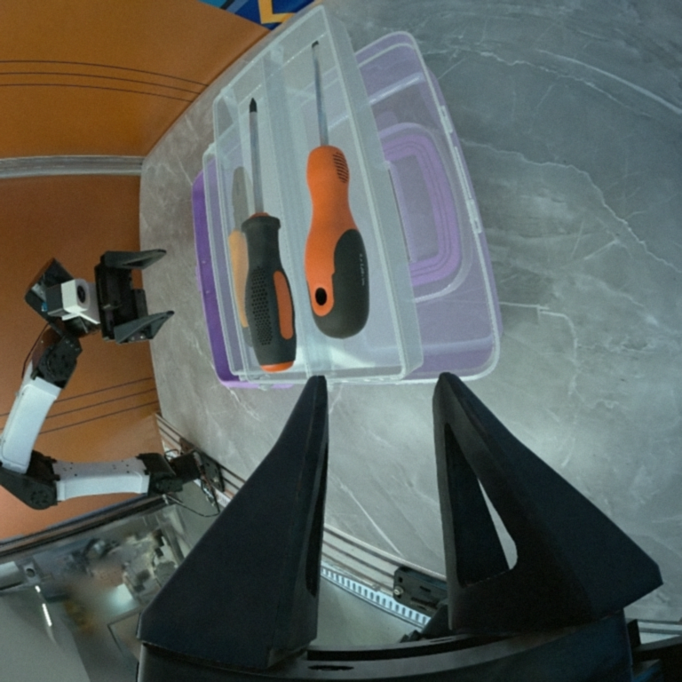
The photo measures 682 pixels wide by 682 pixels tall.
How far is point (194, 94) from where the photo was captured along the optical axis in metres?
0.515

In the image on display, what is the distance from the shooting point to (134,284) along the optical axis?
2.668 feet

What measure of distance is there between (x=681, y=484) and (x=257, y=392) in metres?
0.498

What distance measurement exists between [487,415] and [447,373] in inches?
0.85

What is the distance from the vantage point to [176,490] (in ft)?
1.961

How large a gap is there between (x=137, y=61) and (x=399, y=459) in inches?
28.51

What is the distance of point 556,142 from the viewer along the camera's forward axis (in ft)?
0.581

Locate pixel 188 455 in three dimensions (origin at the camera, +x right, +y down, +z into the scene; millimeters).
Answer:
(-332, 251, 651)

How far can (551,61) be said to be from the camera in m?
0.157

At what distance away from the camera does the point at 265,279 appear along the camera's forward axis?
19.0 cm

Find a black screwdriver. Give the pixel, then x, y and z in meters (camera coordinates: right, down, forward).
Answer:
[265,334], at (-0.043, -0.004, 0.191)

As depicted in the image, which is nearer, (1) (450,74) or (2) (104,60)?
(1) (450,74)

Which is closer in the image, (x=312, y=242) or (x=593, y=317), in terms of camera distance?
(x=312, y=242)

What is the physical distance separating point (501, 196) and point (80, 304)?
40.5 centimetres

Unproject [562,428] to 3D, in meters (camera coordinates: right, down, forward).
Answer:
(0.169, 0.067, 0.212)

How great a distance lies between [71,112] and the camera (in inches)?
16.48

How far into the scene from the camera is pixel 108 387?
0.770 metres

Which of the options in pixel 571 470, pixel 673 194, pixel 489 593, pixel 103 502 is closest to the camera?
pixel 489 593
